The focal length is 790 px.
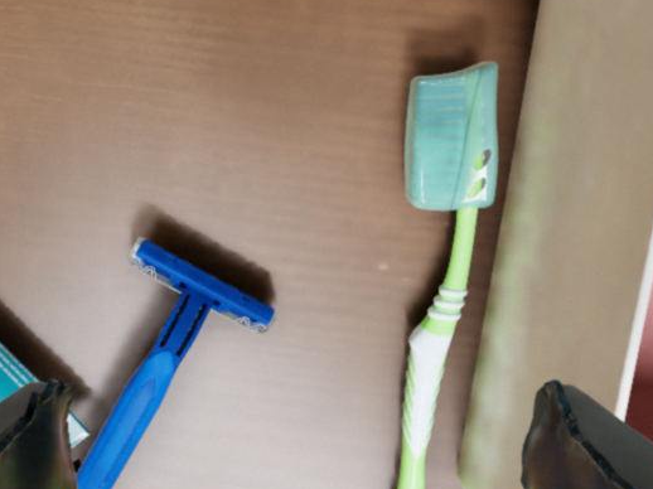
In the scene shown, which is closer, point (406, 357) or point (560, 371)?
point (560, 371)

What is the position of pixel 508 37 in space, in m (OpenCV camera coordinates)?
(0.050, -0.057, 0.217)

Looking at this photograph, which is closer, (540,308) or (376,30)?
(540,308)

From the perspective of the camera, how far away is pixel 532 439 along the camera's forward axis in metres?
0.096

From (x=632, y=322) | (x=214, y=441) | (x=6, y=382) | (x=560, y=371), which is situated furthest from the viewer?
(x=214, y=441)

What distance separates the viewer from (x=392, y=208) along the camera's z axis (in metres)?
0.224

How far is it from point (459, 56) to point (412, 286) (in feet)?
0.218

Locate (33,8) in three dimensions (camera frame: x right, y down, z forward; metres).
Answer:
(-0.079, -0.064, 0.208)

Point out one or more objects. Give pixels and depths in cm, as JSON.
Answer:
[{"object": "blue razor", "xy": [194, 304], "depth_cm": 21.4}]

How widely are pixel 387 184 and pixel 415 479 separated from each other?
0.085 m

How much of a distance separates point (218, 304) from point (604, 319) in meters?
0.108

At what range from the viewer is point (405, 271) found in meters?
0.228

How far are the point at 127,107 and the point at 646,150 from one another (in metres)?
0.136

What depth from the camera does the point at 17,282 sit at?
22.3 centimetres

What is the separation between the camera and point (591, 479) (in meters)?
0.075

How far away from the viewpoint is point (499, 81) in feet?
0.719

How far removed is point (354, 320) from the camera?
230 millimetres

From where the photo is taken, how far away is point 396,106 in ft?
0.718
